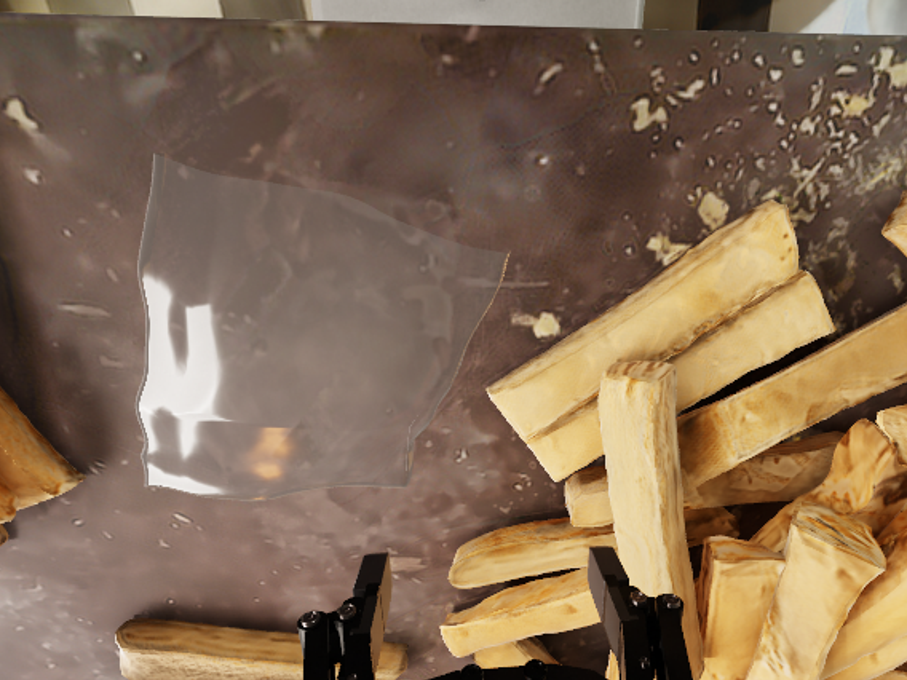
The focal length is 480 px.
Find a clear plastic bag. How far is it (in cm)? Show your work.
Location: (318, 308)
Edges: (145, 317), (456, 375)
Span in the image = √((456 - 145)² + (375 - 317)²) = 316 px
Real span ≈ 14.5 cm
Depth = focal length × real span / span in the image = 480 × 14.5 / 316 = 22.0 cm
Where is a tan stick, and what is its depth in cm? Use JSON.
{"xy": [206, 672], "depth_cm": 32.3}
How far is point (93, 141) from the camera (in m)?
0.225
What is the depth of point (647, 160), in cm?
24.7
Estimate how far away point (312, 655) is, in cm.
12.7
